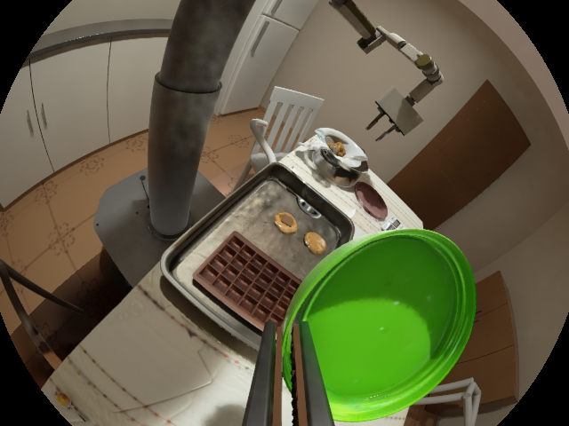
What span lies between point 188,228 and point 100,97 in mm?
1107

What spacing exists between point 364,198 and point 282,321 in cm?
59.2

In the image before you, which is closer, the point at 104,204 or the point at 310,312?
the point at 310,312

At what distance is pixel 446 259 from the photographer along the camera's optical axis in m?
0.083

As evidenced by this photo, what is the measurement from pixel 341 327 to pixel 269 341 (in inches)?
1.58

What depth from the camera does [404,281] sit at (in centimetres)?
8.6

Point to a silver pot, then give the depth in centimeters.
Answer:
(321,150), 63.7 centimeters

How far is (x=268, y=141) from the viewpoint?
1.140m

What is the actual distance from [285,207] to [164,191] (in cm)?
34.7

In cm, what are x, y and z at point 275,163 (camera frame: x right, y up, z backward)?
(-2.5, 13.3, -54.8)

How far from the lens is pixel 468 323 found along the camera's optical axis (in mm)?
67

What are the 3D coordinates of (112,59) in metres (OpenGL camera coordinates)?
(-1.008, 0.904, -0.667)

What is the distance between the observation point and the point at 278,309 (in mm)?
372

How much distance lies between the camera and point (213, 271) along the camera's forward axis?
34.8cm

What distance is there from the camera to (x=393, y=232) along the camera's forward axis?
2.76 inches

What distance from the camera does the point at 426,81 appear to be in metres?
0.435

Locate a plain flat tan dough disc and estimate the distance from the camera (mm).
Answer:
(311, 243), 499 mm

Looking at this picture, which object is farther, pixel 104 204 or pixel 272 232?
pixel 104 204

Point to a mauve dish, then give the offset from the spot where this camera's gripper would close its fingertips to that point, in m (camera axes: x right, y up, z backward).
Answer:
(376, 211), offset (0.362, 0.061, -0.689)

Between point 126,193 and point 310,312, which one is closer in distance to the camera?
point 310,312
